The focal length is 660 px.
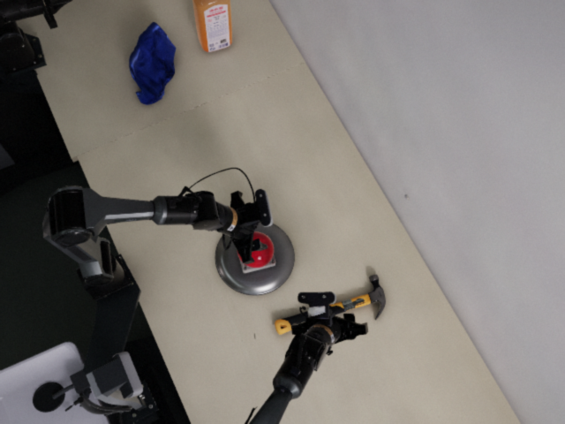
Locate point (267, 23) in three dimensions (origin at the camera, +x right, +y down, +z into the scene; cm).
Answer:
(-4.5, -55.3, 193.6)

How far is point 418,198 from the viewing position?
5.102 feet

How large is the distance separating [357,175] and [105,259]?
698 mm

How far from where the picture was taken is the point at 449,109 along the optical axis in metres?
1.25

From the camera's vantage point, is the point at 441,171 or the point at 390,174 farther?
the point at 390,174

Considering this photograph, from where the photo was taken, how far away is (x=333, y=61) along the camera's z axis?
5.554ft

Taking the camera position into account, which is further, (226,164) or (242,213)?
(226,164)

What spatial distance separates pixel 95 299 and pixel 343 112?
800 mm

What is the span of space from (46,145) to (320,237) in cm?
129.6

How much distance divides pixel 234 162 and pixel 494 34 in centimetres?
88.7

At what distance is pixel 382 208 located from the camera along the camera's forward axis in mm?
1732

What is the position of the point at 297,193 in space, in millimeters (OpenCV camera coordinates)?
(41, -48, 1739)

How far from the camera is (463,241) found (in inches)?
56.04

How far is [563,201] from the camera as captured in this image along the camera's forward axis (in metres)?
1.03

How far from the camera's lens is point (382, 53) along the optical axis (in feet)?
4.62

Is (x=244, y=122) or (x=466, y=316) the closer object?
(x=466, y=316)

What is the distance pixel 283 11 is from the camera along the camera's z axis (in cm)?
188.8
